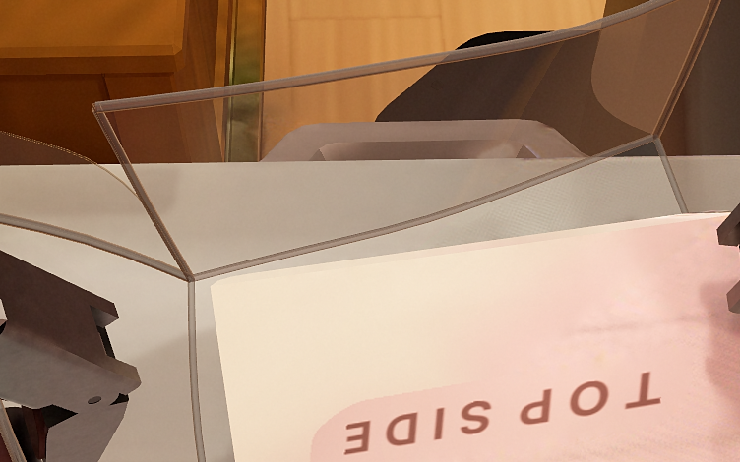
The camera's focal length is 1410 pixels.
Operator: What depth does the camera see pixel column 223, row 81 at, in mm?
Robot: Approximately 1210 millimeters.
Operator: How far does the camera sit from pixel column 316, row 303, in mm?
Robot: Approximately 558 millimeters.
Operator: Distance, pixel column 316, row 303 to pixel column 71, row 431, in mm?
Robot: Approximately 110 millimeters.
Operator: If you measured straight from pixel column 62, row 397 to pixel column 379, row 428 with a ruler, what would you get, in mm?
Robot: Approximately 128 millimeters.
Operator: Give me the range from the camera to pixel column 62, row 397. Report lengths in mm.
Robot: Approximately 476 millimeters.
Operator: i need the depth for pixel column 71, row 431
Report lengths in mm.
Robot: Approximately 503 millimeters.
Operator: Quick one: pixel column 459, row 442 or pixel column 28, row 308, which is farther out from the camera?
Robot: Pixel column 459, row 442.
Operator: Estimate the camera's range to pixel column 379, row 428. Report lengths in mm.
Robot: Approximately 542 millimeters.
